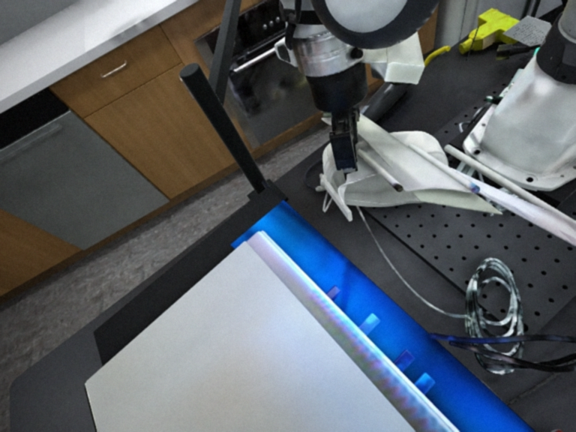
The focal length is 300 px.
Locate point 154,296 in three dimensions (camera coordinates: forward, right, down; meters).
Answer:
(0.462, -0.204, 0.124)

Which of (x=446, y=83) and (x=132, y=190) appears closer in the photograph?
(x=446, y=83)

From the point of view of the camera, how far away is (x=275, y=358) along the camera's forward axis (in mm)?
326

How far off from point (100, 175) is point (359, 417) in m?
1.470

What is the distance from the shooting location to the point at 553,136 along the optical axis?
377 mm

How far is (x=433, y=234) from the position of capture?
463 mm

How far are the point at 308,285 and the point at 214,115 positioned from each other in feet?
0.861

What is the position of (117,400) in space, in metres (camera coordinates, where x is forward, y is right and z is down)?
(0.353, -0.200, 0.217)

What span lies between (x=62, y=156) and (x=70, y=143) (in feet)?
0.237

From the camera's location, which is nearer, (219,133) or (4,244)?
(219,133)

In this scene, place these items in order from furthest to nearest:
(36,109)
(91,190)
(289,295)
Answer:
(91,190)
(36,109)
(289,295)

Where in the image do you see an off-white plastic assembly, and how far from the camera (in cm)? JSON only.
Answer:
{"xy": [412, 169], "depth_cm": 41.0}

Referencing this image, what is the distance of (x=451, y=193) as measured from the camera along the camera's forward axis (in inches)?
15.12

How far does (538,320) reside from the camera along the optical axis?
36.9cm

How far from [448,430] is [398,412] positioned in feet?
0.135

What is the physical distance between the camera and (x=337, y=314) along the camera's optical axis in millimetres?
335

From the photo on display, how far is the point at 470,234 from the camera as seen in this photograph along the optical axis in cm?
44.7

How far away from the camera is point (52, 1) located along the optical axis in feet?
4.484
